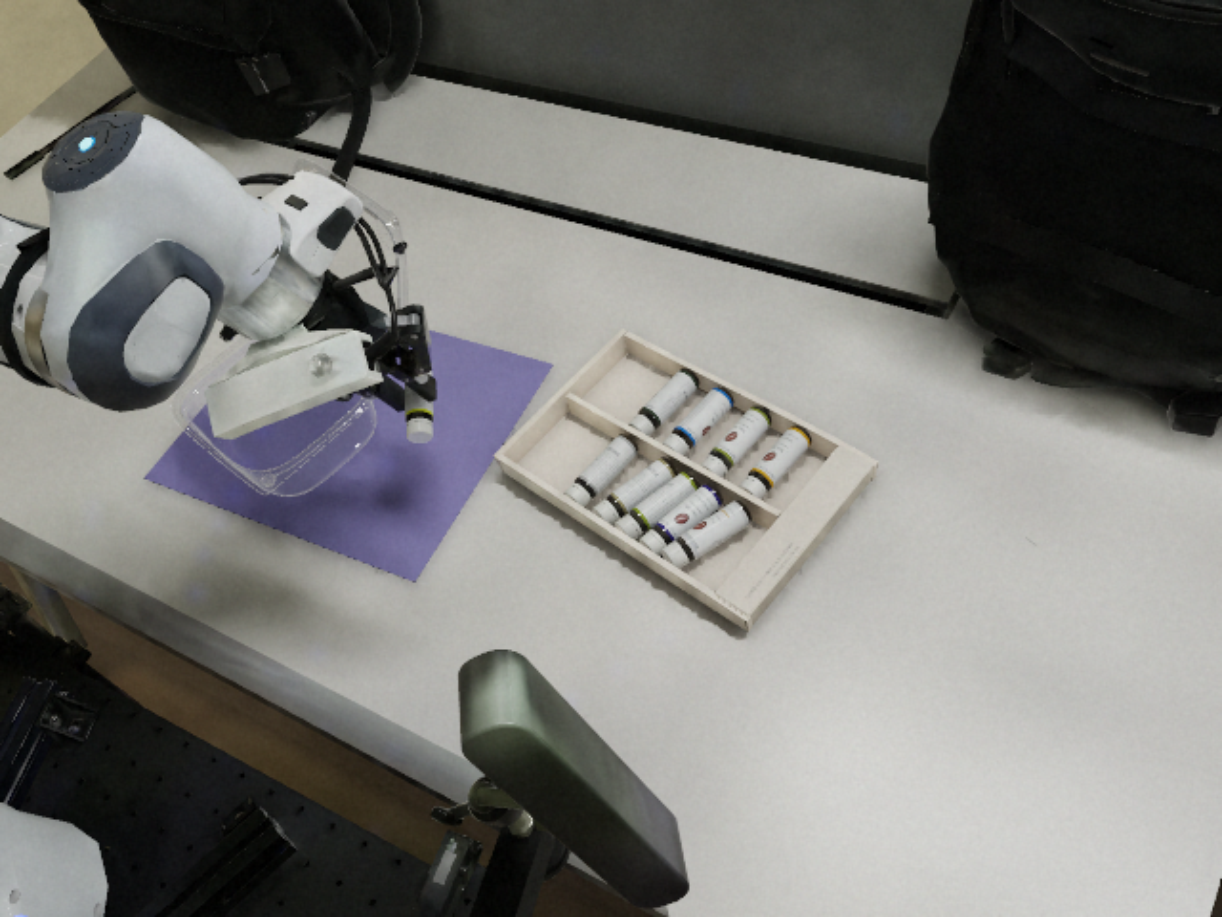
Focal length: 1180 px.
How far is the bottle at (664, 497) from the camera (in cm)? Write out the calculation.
Real size ≈ 6.2 cm
Opposite edges: (637, 521), (692, 475)
Size in pixels = √((692 − 637)² + (521 − 475)²) = 72 px
Distance from the camera = focal length × real size ÷ size in pixels = 1180 × 6.2 ÷ 72 = 101.6 cm
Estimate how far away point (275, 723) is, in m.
1.798
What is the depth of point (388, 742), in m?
0.935
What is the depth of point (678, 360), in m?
1.084
